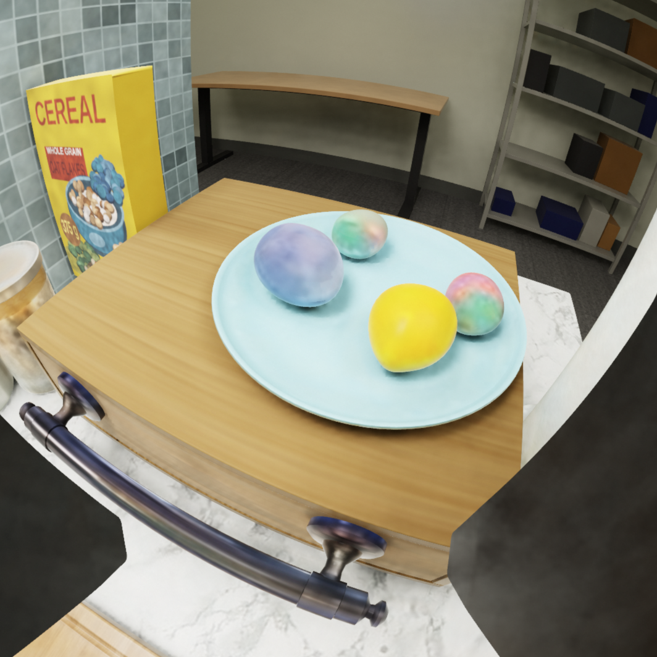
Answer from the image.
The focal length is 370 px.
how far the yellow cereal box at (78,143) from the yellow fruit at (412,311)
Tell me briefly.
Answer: Around 38.6 centimetres.
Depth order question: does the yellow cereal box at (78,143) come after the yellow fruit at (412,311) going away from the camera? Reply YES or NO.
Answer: YES
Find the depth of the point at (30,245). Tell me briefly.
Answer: Approximately 28.8 centimetres.
